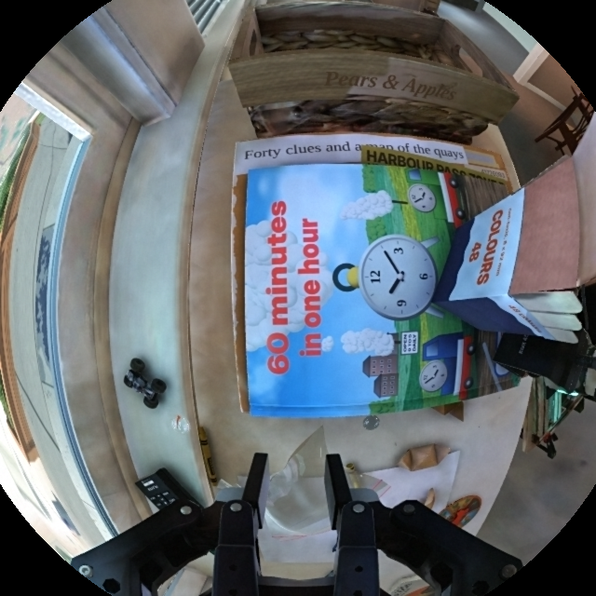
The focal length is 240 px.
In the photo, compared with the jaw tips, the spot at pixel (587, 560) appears lower.
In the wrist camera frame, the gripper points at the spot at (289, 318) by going up.
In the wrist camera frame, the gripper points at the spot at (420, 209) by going up.
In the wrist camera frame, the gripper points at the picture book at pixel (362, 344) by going up.
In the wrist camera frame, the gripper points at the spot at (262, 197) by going up.
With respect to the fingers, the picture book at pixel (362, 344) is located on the right.
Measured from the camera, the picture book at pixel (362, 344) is 16.9 cm away.
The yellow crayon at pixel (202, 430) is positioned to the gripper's left.
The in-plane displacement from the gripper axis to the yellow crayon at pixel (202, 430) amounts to 10.9 cm left and 6.1 cm down.
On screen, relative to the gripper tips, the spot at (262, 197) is higher.
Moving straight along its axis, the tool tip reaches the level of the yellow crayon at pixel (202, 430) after 12.5 cm.
